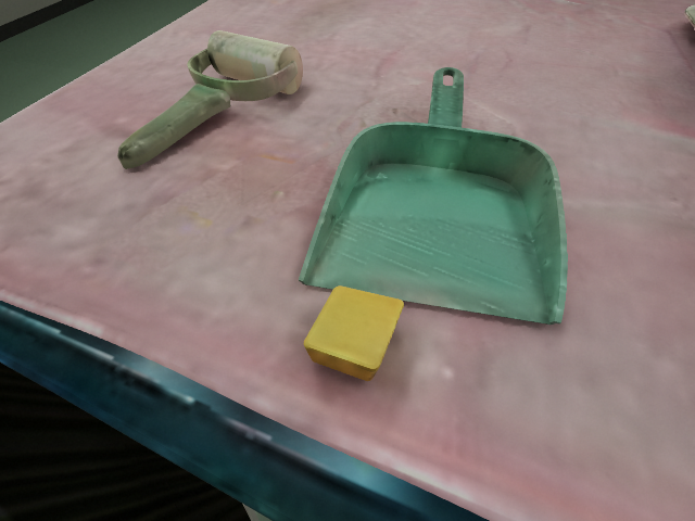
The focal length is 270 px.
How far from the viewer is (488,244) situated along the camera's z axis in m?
0.176

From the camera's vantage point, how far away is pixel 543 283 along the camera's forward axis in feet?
0.520

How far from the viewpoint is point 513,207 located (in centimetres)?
19.3

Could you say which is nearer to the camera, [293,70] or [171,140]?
[171,140]

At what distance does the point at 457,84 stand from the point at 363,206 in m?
0.132

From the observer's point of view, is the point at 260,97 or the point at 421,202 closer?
the point at 421,202

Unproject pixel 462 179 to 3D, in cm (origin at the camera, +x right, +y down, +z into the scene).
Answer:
(8.8, -6.2, 21.1)

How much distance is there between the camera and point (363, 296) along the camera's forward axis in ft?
0.429

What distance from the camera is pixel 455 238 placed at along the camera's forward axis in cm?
18.0

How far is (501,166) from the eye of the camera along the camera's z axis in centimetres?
20.3

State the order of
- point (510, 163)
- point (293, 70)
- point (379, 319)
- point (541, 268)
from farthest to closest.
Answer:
point (293, 70), point (510, 163), point (541, 268), point (379, 319)

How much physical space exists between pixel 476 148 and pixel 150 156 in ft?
0.892

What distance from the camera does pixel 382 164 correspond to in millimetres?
224

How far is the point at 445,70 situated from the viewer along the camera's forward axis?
0.231 m

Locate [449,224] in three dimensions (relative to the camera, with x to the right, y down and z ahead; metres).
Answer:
(0.069, -0.025, 0.187)

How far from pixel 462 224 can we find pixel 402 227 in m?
0.040

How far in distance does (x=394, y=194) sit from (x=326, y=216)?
0.060 meters
